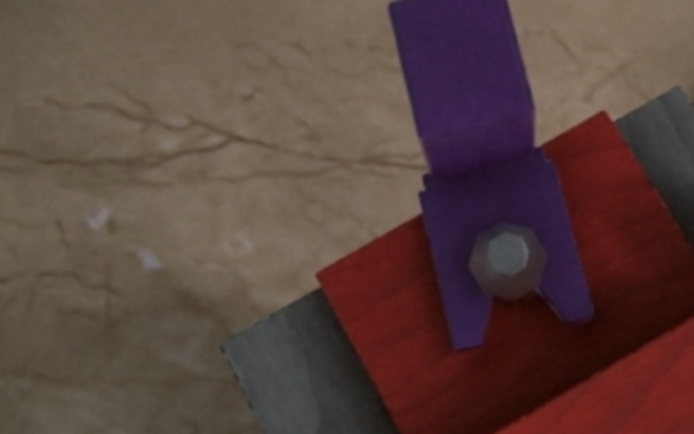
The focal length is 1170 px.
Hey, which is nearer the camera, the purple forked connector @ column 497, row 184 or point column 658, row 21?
The purple forked connector @ column 497, row 184 is nearer.
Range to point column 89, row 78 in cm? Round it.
Somewhere near 34 cm.
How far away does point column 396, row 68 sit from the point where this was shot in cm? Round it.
32 cm or so.
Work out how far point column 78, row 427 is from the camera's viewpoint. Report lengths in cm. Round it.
About 32 cm.
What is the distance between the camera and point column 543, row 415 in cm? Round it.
That's 12 cm.
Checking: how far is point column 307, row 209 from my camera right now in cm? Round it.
32 cm from the camera.
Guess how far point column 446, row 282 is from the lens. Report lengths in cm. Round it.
I'd estimate 15 cm.
